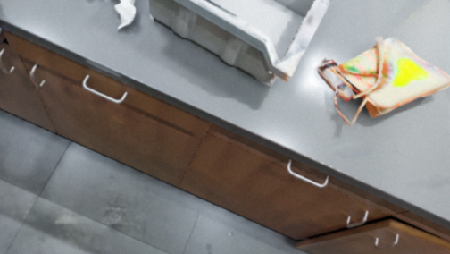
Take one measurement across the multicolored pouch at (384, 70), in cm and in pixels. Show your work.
Physical size ≈ 14.9 cm
Opposite edges: (374, 45), (399, 106)
Apparent size = √((399 - 374)² + (106 - 45)²) = 66 px
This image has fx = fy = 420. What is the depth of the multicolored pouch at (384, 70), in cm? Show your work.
Depth = focal length × physical size / apparent size = 420 × 14.9 / 66 = 94.8 cm
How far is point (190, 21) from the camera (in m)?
0.862
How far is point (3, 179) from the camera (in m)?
1.619
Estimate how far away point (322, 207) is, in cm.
118.7
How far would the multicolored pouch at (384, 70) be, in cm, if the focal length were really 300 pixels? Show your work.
Depth = focal length × physical size / apparent size = 300 × 14.9 / 66 = 67.7 cm
